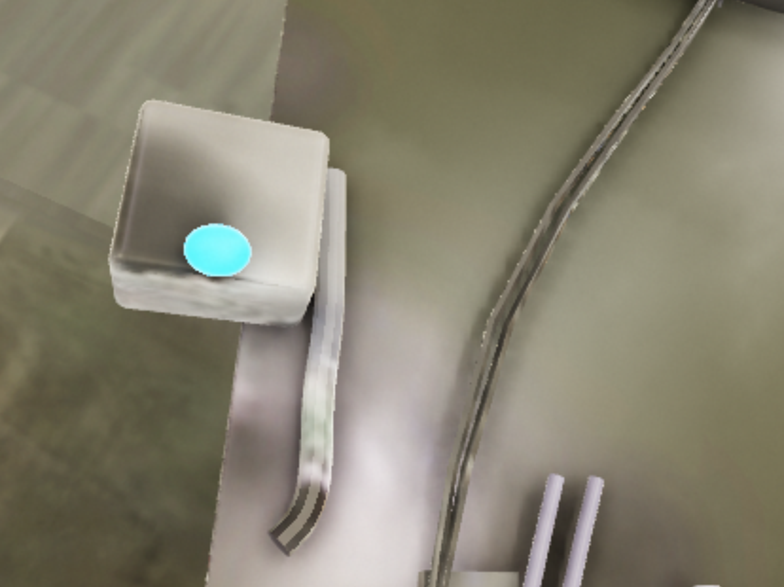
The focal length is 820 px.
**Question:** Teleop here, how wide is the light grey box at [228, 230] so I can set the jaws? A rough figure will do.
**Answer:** 7 centimetres

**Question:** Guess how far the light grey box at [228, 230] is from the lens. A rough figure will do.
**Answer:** 28 centimetres

